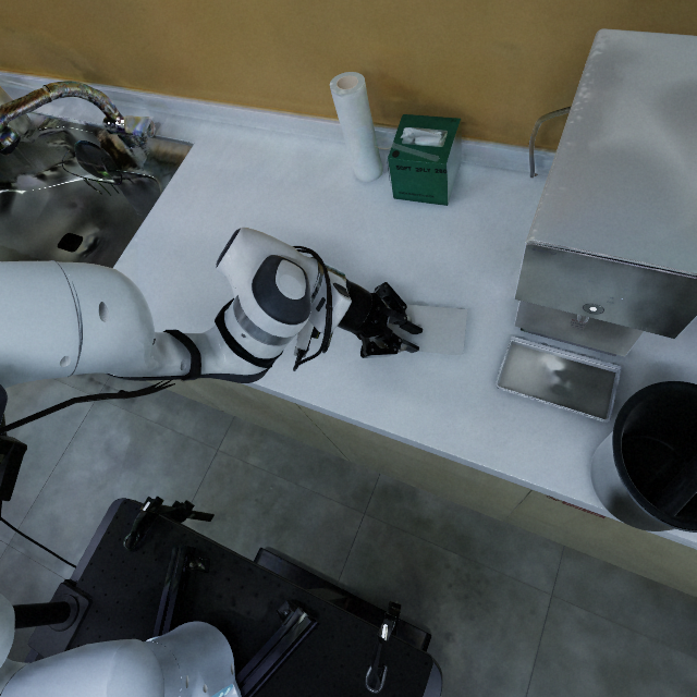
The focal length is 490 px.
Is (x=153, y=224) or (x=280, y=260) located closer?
(x=280, y=260)

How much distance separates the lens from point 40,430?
1989mm

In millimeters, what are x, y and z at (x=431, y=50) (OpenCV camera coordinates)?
(147, -527, 874)

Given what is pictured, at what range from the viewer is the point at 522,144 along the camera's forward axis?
0.959 metres

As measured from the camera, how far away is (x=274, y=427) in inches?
59.74

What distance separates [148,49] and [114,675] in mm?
1242

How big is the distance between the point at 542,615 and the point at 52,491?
1.747m

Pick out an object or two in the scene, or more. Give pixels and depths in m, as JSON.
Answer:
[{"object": "drip tray", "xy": [571, 388], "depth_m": 0.795}, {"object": "white paper towel roll", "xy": [344, 88], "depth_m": 0.918}, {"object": "grey bin", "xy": [615, 492], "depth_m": 0.648}, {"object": "faucet", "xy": [129, 129], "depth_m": 1.154}, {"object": "green tissue box", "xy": [426, 175], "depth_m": 0.944}]

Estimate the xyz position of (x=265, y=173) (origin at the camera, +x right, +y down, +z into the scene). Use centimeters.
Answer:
(-19.2, -40.3, 114.0)

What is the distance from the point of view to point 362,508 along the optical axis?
162.4 centimetres

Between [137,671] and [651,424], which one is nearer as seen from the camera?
[137,671]

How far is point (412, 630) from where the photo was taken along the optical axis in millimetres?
1430

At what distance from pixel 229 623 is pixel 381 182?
0.897 metres

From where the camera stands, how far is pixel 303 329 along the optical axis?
2.623 feet

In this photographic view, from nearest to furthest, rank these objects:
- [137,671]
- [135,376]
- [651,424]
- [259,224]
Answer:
[137,671]
[135,376]
[651,424]
[259,224]

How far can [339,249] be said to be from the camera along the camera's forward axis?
1.011m

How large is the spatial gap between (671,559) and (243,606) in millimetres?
792

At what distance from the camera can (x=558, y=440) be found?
2.552ft
